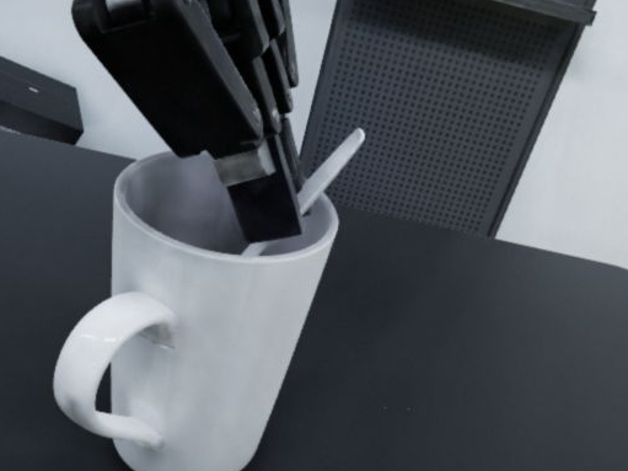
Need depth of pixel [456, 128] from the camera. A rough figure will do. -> 94 centimetres.
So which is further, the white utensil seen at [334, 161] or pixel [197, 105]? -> The white utensil seen at [334, 161] is further away.
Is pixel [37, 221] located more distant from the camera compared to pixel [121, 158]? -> No
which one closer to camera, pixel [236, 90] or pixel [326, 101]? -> Looks like pixel [236, 90].
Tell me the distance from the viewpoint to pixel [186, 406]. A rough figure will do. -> About 27 centimetres from the camera.
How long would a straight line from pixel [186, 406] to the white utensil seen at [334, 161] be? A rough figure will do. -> Roughly 11 centimetres in a straight line.
